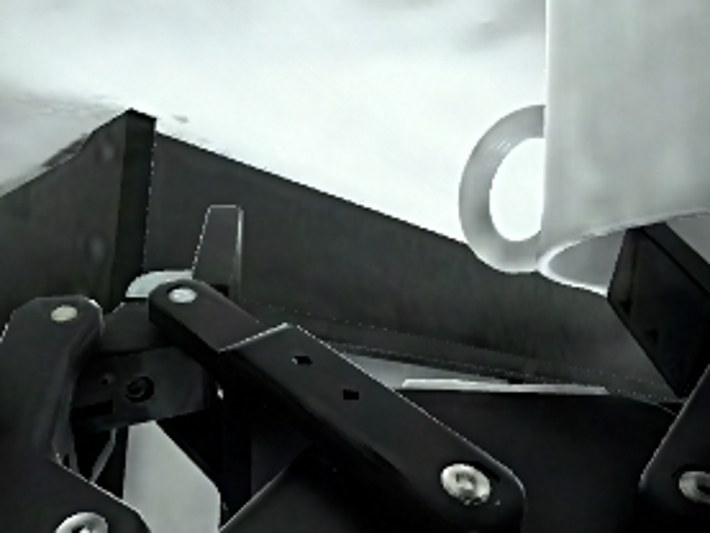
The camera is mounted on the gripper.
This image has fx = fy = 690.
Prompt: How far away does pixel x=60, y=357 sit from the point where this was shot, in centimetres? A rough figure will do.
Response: 9

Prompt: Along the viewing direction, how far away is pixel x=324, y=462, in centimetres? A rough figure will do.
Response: 8

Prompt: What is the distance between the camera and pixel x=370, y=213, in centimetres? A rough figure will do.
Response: 38

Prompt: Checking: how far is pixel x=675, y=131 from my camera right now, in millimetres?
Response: 125

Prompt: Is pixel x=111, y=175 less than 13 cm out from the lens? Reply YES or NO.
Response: NO.

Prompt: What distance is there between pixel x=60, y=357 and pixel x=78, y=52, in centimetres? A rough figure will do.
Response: 17

